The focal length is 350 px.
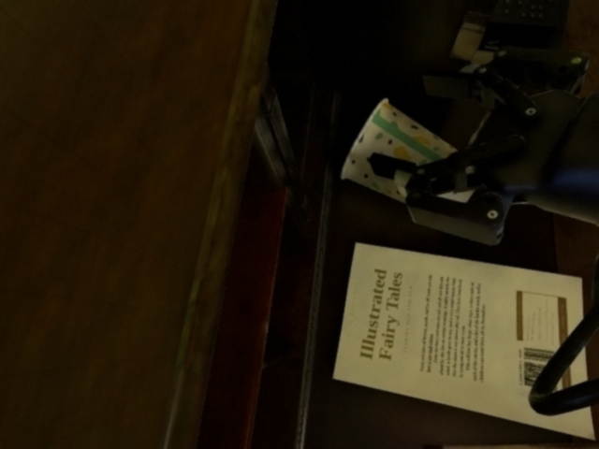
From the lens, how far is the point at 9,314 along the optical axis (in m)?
0.115

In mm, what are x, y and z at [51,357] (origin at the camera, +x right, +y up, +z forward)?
(-77, -42, 109)

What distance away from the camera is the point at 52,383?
0.106 meters

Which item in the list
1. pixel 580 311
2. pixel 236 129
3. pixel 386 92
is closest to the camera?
pixel 236 129

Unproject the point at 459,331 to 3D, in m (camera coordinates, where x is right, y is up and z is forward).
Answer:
(0.140, -0.094, 0.306)

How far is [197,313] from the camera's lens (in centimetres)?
10.8

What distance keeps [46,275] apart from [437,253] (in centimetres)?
32.4

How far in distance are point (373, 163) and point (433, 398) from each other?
7.78 inches

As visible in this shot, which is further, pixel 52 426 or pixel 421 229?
pixel 421 229

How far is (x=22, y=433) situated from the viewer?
103 mm

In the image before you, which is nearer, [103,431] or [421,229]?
[103,431]

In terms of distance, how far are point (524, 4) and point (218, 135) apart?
1.321 feet

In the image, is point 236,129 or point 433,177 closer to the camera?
point 236,129

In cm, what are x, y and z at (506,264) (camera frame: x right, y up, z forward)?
(20.2, -3.9, 33.9)

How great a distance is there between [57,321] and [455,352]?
29.4 cm

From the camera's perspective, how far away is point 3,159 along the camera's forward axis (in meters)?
0.135

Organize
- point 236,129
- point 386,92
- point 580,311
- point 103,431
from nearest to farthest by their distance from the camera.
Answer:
point 103,431, point 236,129, point 580,311, point 386,92

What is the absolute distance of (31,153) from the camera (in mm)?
134

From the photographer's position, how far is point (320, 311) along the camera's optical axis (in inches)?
13.75

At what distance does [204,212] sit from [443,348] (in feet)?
0.878

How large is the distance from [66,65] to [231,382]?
18.4cm

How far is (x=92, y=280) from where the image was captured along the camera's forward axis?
115mm

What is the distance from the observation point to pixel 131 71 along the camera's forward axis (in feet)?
0.456
